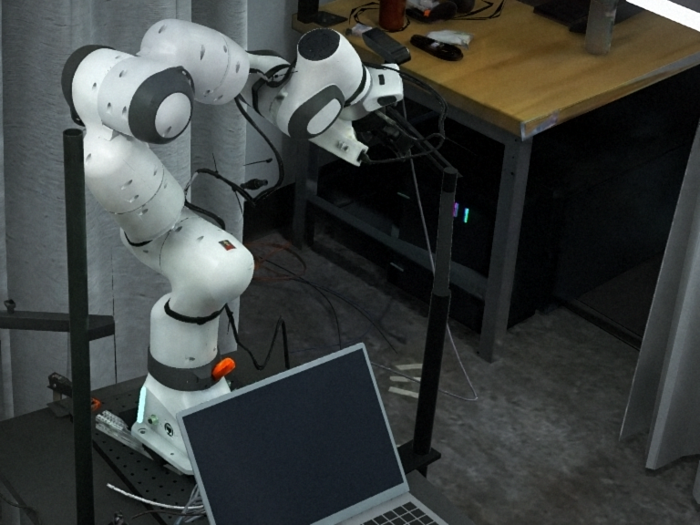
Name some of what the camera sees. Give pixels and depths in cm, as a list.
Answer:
- crumpled white packet (461, 36): 489.6 cm

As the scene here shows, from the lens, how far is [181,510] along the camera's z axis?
2661 mm

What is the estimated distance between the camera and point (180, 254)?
8.491ft

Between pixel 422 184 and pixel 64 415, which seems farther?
pixel 422 184

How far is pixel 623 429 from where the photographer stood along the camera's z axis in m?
4.543

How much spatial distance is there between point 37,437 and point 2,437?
0.059 metres

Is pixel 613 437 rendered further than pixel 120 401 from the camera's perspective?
Yes

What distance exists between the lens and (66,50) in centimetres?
296.9

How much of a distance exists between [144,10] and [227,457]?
1.025 metres

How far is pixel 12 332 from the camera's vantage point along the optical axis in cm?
330.5

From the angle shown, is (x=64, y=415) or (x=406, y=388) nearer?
(x=64, y=415)

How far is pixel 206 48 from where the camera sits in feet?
8.052

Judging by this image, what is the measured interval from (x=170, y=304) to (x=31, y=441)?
1.274ft

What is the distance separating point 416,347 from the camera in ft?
16.135

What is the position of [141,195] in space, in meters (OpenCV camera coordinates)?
(-0.306, -0.098, 2.457)

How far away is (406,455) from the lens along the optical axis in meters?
2.849

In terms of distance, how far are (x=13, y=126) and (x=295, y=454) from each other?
0.988 meters

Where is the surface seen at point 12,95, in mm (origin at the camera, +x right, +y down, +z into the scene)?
(-616, -305, 3047)
